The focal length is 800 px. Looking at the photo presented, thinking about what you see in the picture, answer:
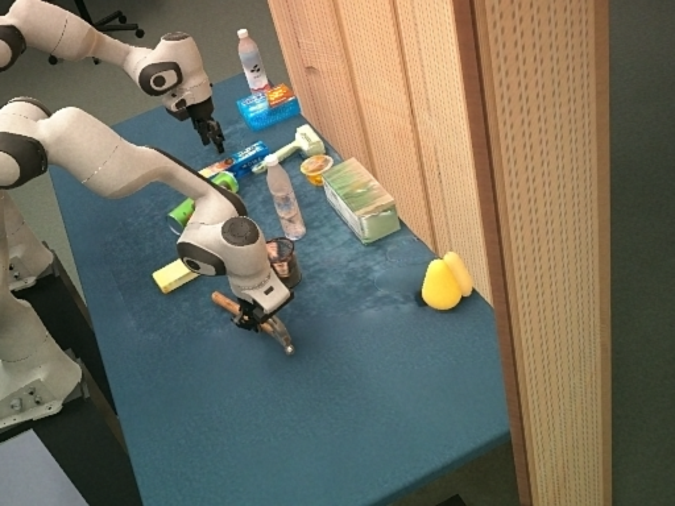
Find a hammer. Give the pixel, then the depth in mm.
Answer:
(284, 336), 1711 mm

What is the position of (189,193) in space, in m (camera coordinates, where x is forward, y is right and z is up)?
(1.598, -0.295, 0.119)

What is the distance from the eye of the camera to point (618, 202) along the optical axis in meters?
2.989

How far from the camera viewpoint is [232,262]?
1529mm

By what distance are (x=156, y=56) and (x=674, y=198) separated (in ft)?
6.366

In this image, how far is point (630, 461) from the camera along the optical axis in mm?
2173

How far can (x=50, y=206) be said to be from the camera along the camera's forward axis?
152.62 inches

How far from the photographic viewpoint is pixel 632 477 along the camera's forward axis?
7.011 ft

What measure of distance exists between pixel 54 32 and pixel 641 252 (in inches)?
78.41

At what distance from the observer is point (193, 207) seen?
7.079ft

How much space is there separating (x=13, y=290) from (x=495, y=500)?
1.401m

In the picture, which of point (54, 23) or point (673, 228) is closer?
point (54, 23)

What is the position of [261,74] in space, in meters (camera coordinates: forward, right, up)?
(2.581, -0.243, 0.574)

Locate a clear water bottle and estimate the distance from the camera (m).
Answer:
(289, 222), 2.007 m

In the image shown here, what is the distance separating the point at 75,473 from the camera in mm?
1889

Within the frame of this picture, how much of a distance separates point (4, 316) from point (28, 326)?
8.4 cm

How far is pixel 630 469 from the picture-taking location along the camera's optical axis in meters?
2.155

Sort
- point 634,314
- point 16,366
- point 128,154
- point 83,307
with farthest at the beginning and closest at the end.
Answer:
point 634,314 > point 83,307 > point 16,366 > point 128,154

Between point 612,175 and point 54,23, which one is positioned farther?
point 612,175
